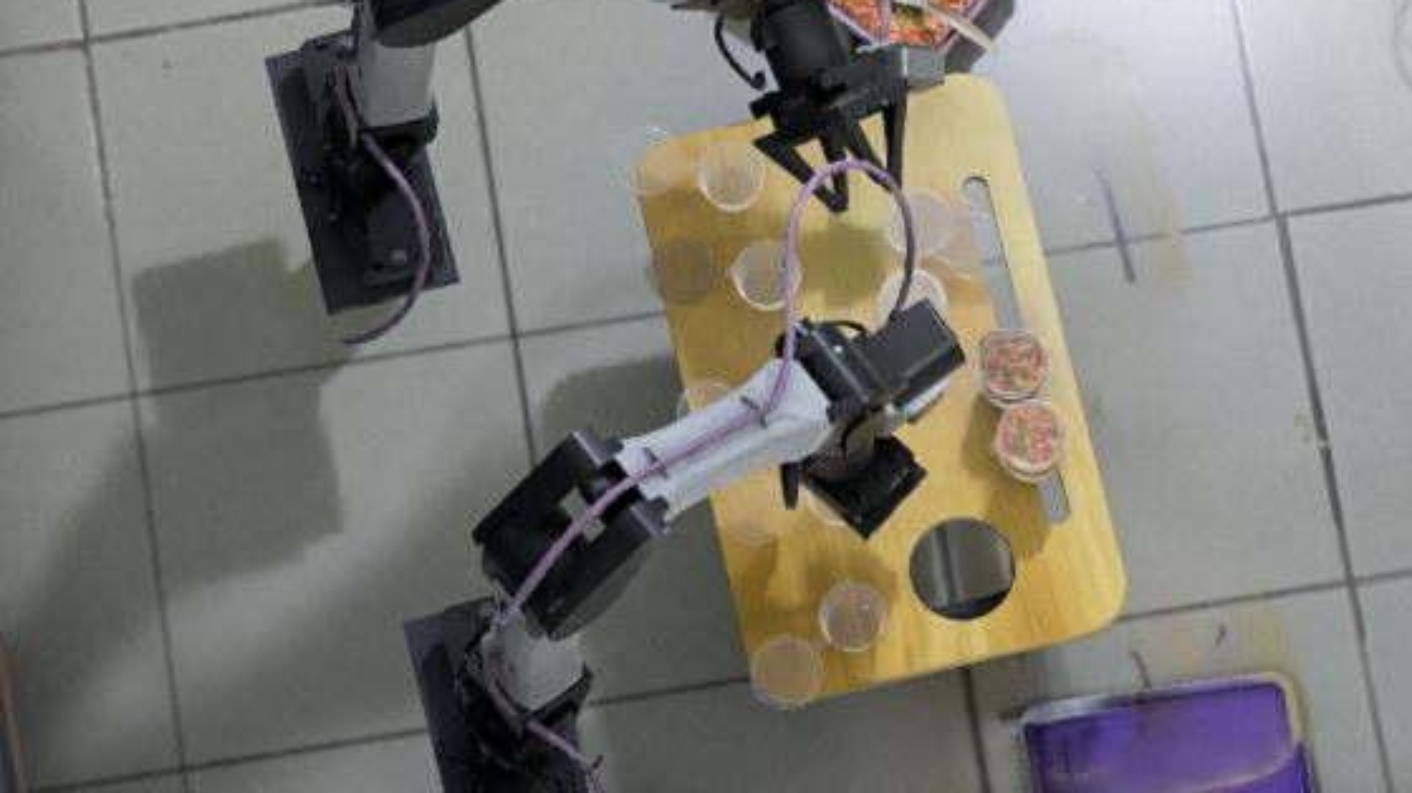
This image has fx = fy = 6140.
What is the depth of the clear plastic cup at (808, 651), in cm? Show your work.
Real size ≈ 12.1 cm
Endpoints: (755, 698), (878, 592)
Size in the image = √((878 − 755)² + (698 − 592)²) = 162 px
Depth = focal length × real size / size in the image = 6140 × 12.1 / 162 = 458.6 cm
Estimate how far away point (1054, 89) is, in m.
4.93
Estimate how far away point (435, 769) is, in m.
4.74
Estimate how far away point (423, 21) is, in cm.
427.3
